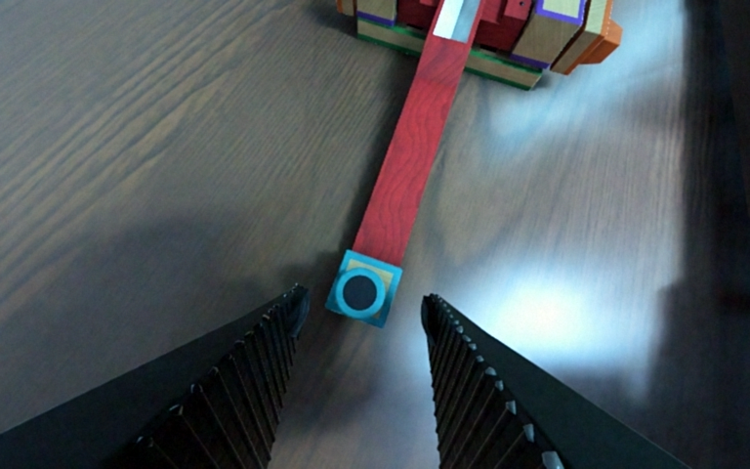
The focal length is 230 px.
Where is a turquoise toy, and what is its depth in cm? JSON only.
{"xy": [365, 290], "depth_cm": 8.4}
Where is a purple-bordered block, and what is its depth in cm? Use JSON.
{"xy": [544, 35], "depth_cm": 16.0}
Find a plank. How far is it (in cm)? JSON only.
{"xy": [397, 214], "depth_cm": 13.8}
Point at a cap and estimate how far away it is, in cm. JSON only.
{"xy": [599, 26], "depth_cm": 15.0}
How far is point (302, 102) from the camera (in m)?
0.182
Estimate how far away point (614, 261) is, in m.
0.160
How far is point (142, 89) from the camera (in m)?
0.176
